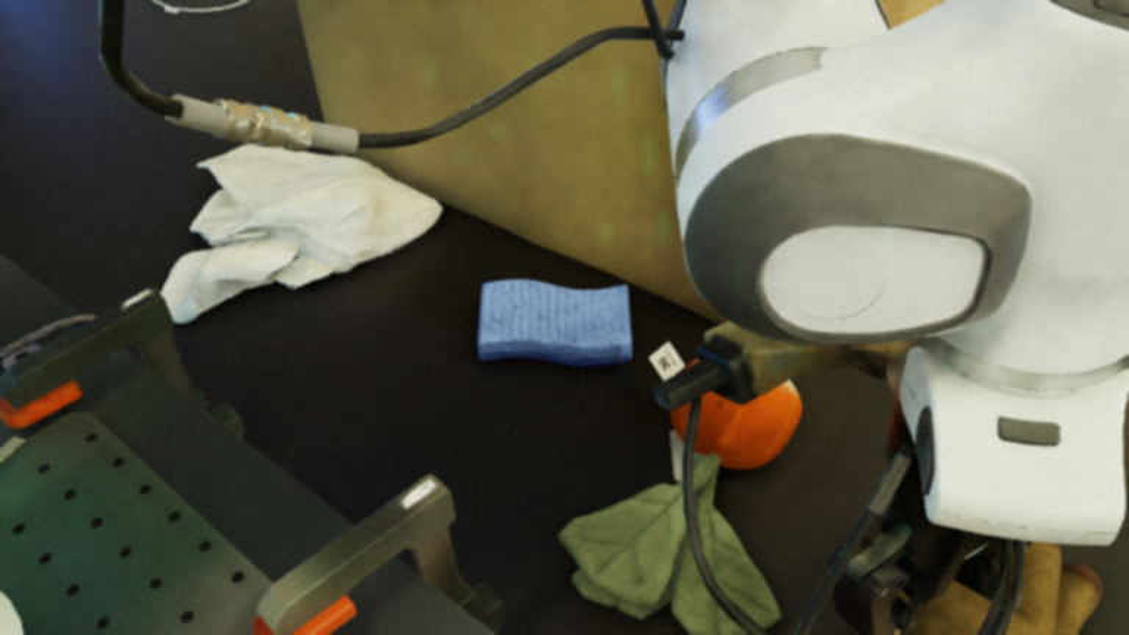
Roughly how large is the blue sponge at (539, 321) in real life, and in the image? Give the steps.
Real size ≈ 11.0 cm
Opposite edges: (479, 318), (630, 327)
Size in pixels = √((630 - 479)² + (327 - 318)²) = 151 px
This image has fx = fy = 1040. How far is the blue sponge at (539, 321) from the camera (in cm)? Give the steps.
Distance from the camera = focal length × real size / size in pixels = 1040 × 11.0 / 151 = 75.8 cm
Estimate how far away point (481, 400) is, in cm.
73.0
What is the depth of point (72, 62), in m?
1.145
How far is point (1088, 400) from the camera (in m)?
0.381
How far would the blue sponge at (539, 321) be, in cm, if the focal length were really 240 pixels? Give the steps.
Distance from the camera = focal length × real size / size in pixels = 240 × 11.0 / 151 = 17.5 cm
